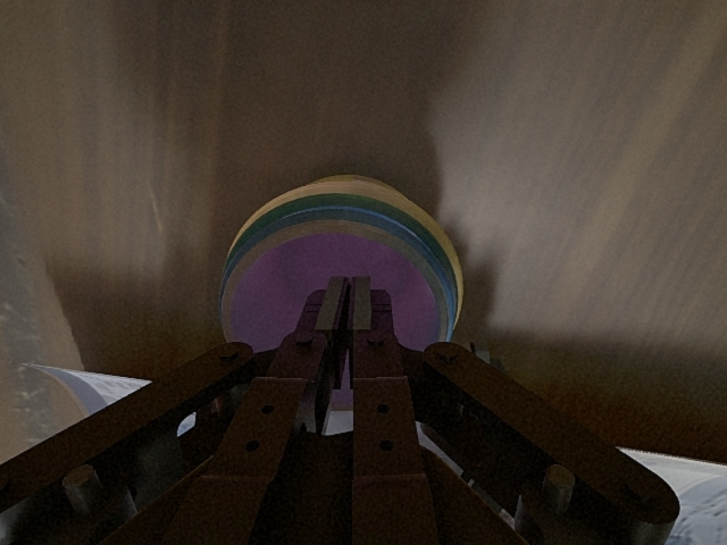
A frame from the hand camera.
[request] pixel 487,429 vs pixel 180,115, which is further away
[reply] The more distant is pixel 180,115.
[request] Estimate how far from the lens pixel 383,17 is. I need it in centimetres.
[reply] It's roughly 15 cm from the lens.
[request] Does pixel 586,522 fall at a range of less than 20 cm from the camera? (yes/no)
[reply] Yes.
